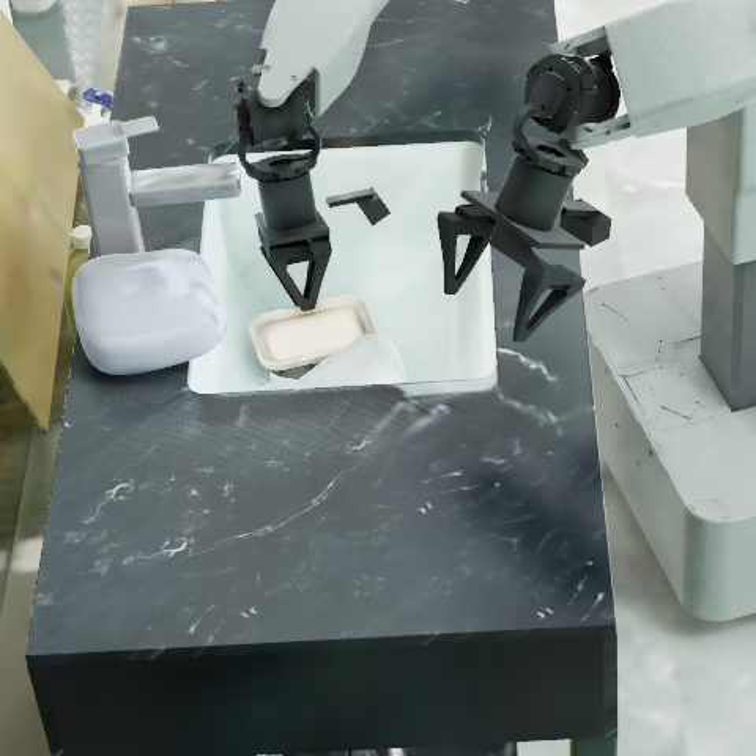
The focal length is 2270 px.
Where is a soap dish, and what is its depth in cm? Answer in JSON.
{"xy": [274, 348], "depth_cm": 241.7}
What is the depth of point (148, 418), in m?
2.157
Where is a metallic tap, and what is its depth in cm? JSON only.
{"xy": [104, 145], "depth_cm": 219.4}
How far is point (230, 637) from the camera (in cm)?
194.6
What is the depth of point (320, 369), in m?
2.356
